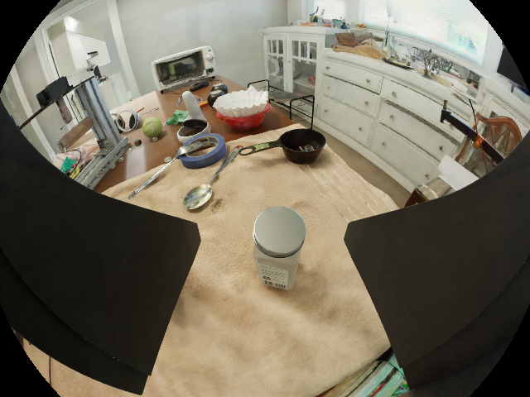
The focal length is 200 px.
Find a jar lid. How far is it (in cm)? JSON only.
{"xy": [281, 230], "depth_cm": 15.2}
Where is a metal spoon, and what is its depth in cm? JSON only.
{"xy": [193, 145], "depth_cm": 39.4}
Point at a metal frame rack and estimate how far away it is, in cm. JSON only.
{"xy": [96, 107], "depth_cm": 34.8}
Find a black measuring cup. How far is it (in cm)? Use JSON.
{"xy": [293, 144], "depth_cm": 40.2}
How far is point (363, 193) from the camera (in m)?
0.310
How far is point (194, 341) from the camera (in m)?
0.178
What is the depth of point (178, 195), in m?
0.339
